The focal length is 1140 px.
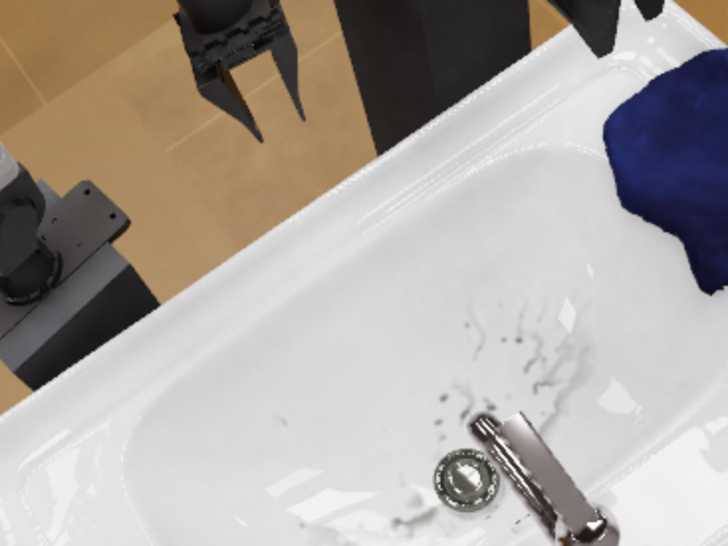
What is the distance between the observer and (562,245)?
3.444ft

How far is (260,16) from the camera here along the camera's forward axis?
3.024 feet

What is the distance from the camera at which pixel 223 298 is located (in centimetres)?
98.0

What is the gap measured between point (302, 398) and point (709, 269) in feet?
1.174

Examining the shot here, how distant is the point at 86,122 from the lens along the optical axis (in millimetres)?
2068

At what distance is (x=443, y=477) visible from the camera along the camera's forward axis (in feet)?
3.314

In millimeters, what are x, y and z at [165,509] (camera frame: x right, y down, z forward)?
(-168, 201, 947)

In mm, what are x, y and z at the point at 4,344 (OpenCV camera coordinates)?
(-314, 62, 969)

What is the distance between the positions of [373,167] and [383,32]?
238 mm

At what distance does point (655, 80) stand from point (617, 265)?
0.521 feet

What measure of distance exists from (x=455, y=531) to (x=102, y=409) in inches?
12.77

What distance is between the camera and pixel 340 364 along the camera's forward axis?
3.384 feet

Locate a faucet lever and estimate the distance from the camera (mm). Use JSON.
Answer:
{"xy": [578, 517], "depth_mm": 693}

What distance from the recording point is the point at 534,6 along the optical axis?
2.015 m

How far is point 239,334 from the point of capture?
3.209 ft
